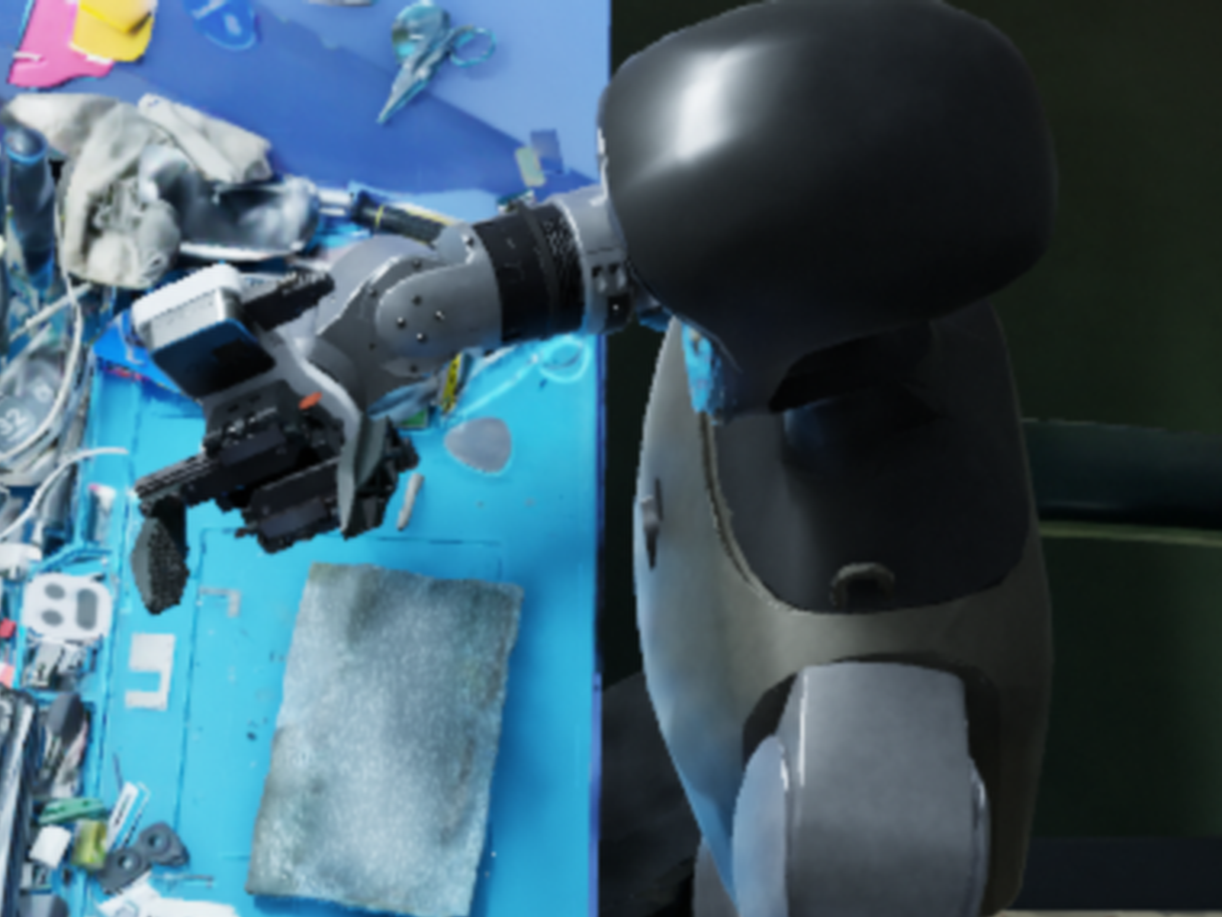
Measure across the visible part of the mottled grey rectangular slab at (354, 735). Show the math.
Actual size ≈ 9.9 cm
Opposite edges: (276, 722), (494, 758)
Size in the image = sqrt((494 - 276)^2 + (758 - 722)^2) = 221 px
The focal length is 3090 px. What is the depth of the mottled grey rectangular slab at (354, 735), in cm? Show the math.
Depth = focal length * actual size / size in the image = 3090 * 9.9 / 221 = 138.4 cm
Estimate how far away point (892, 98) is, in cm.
91.8
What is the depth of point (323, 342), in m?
1.318
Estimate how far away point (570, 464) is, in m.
1.480
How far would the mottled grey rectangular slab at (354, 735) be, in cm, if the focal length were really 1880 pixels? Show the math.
Depth = focal length * actual size / size in the image = 1880 * 9.9 / 221 = 84.2 cm
